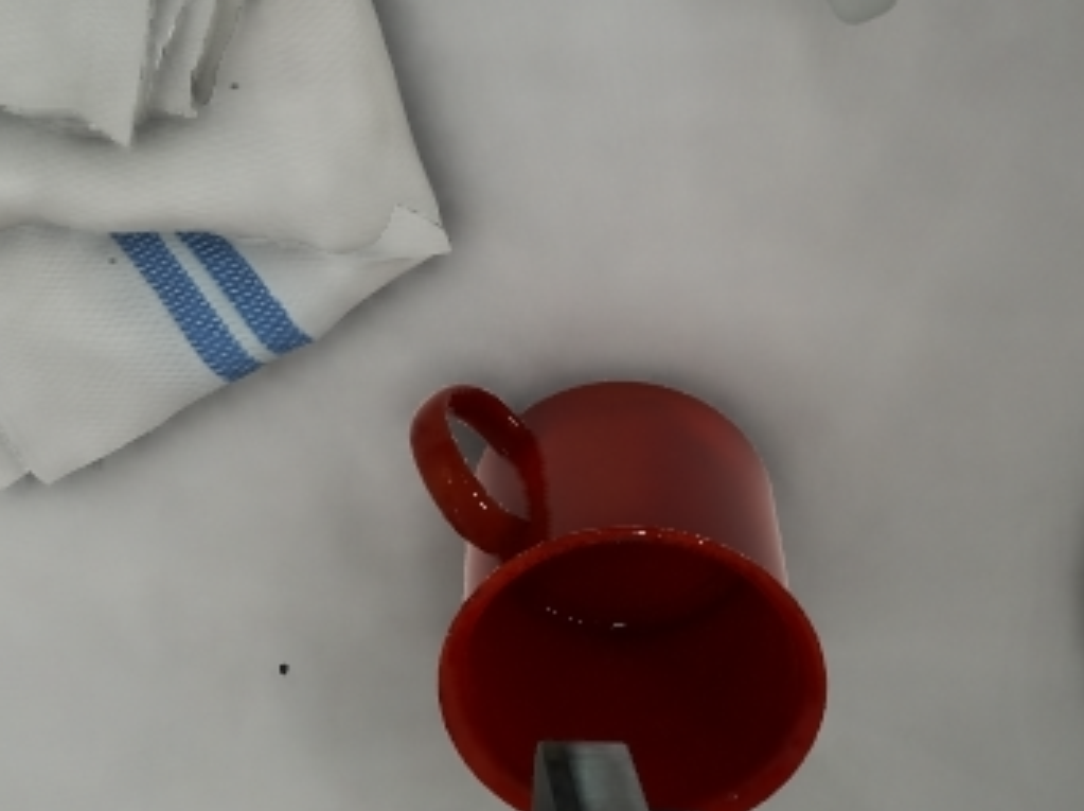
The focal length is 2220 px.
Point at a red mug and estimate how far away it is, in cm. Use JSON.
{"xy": [704, 618], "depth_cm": 59.5}
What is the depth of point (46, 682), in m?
0.64
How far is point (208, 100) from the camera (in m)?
0.54
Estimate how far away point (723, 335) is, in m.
0.56
